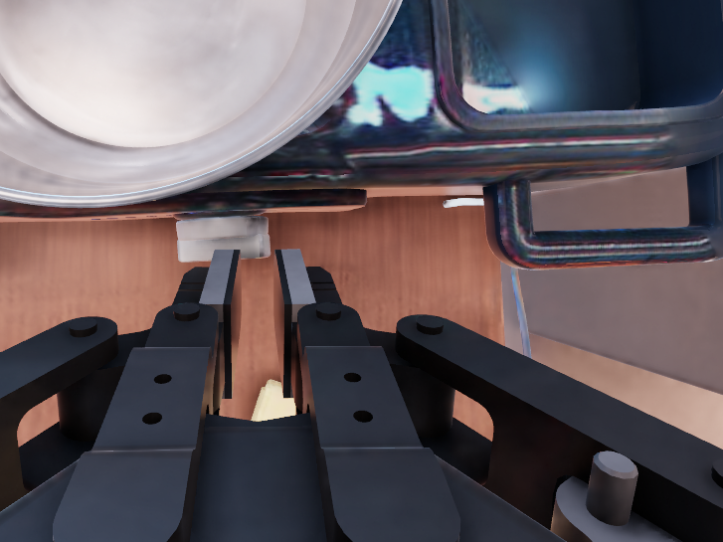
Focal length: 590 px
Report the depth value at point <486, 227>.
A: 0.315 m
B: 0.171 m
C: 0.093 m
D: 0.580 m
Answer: B: 0.171 m
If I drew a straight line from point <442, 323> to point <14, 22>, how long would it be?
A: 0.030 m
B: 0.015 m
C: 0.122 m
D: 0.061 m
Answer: C: 0.122 m
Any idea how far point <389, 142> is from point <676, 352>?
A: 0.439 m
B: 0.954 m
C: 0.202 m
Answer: A: 0.439 m
